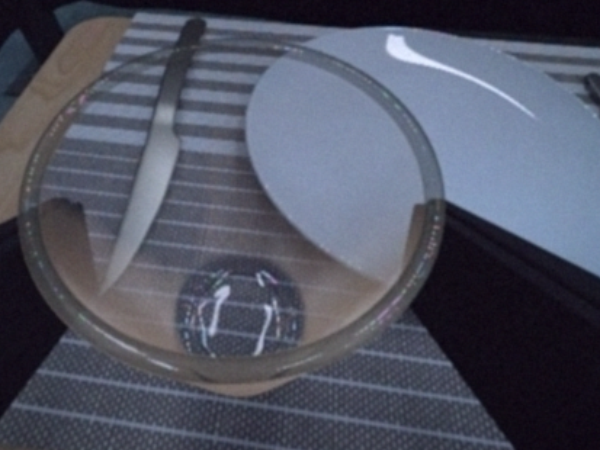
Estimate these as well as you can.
<question>How much more distant than the point at 3,356 is the point at 215,437? Answer in centimeters. No need to be exact.</question>
<answer>8</answer>
<question>The point at 571,113 vs the point at 555,64, which is nearer the lens?</question>
<answer>point at 571,113</answer>
<question>What's the distance between the point at 571,113 and the point at 461,395? Answer in centimeters. No need to be exact.</question>
<answer>18</answer>
